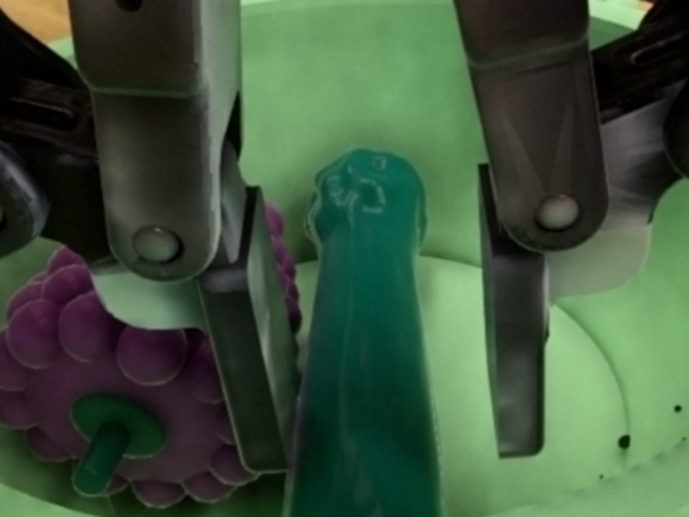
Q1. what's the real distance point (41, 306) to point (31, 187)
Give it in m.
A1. It comes to 0.046 metres.

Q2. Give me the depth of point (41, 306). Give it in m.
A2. Approximately 0.148 metres.

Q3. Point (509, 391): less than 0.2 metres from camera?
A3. Yep.

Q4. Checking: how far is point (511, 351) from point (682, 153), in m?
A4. 0.034 metres or so.

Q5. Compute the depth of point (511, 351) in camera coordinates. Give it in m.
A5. Around 0.119 metres.

